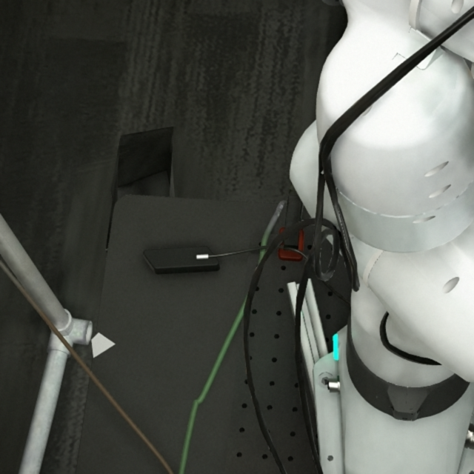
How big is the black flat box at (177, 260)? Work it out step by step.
Actual span ≈ 7.4 cm
Edge pixels: (146, 262), (216, 258)
Span in pixels = sqrt((216 - 146)^2 + (262 - 258)^2) = 70 px
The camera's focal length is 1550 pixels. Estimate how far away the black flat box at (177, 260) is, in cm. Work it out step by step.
Depth = focal length * actual span / span in pixels = 1550 * 7.4 / 70 = 163.9 cm
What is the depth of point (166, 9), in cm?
282.6
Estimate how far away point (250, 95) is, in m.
2.738
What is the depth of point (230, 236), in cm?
163.8
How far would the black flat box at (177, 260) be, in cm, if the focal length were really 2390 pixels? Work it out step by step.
Depth = focal length * actual span / span in pixels = 2390 * 7.4 / 70 = 252.7 cm
